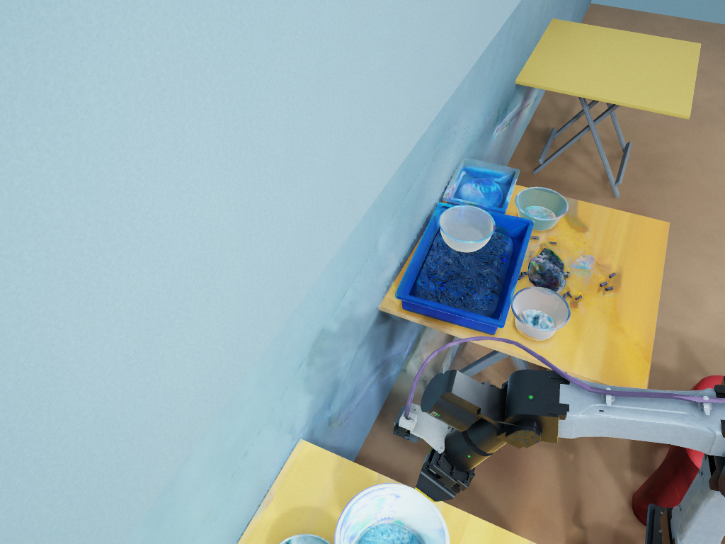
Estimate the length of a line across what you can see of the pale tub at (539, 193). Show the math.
Physical span ≈ 13.3 cm
Edges: (523, 189), (557, 222)
Span in pixels = sqrt((557 - 523)^2 + (222 - 189)^2) = 47 px
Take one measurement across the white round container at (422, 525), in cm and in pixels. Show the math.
Physical span ≈ 15.3 cm
Edges: (341, 513), (441, 513)
Span in pixels = 441 - 341 = 100 px
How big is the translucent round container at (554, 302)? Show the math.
Physical span ≈ 12.5 cm
Edges: (512, 297), (564, 326)
Span in pixels = sqrt((564 - 512)^2 + (326 - 297)^2) = 60 px
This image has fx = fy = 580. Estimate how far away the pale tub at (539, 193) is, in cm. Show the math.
Depth = focal length * physical span / span in pixels = 580 * 13.3 / 47 = 164.1 cm
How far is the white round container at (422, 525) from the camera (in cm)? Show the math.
Depth = focal length * physical span / span in pixels = 580 * 15.3 / 100 = 88.7 cm
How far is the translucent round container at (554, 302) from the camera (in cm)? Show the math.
Depth = focal length * physical span / span in pixels = 580 * 12.5 / 60 = 120.8 cm
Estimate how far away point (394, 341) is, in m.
1.626
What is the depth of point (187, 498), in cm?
78.4
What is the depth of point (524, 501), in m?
1.536
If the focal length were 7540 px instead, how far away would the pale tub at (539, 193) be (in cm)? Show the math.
Depth = focal length * physical span / span in pixels = 7540 * 13.3 / 47 = 2133.7 cm
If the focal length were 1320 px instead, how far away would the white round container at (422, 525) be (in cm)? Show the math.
Depth = focal length * physical span / span in pixels = 1320 * 15.3 / 100 = 202.0 cm
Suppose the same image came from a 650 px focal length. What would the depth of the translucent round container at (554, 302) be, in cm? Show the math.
Depth = focal length * physical span / span in pixels = 650 * 12.5 / 60 = 135.4 cm
